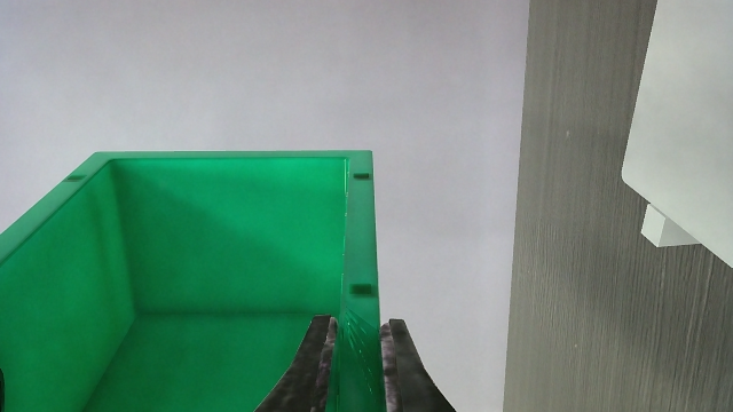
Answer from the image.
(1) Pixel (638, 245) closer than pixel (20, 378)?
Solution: no
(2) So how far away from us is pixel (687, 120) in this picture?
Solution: 194 millimetres
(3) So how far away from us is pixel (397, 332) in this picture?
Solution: 163 millimetres
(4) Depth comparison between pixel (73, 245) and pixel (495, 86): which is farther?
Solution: pixel (495, 86)
